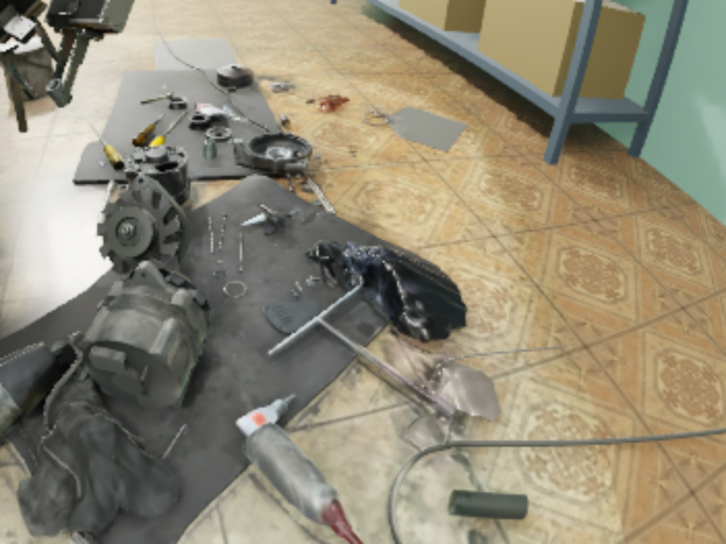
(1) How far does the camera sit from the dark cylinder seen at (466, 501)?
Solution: 53.7 cm
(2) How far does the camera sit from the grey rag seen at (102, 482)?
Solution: 46.8 cm
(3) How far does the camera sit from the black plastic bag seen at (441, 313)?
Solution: 75.9 cm
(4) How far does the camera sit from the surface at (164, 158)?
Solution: 86.3 cm
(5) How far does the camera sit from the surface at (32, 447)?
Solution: 49.3 cm
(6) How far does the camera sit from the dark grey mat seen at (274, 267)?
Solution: 82.2 cm
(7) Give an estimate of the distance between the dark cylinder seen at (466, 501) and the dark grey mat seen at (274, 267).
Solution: 47.5 cm
